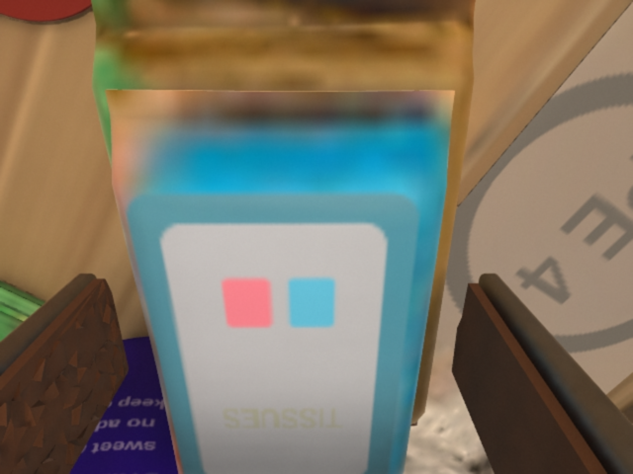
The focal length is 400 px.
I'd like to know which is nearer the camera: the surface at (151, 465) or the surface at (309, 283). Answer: The surface at (309, 283).
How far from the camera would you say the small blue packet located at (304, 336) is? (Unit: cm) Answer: 7.3 cm.
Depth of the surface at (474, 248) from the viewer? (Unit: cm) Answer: 21.6 cm.
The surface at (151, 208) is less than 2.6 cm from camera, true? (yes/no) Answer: No.
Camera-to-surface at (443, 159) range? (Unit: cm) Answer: 6.4 cm.
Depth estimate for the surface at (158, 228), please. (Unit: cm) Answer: 6.3 cm.
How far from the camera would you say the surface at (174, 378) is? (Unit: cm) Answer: 7.8 cm.
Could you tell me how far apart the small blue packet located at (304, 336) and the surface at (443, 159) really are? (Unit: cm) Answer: 3.9 cm.
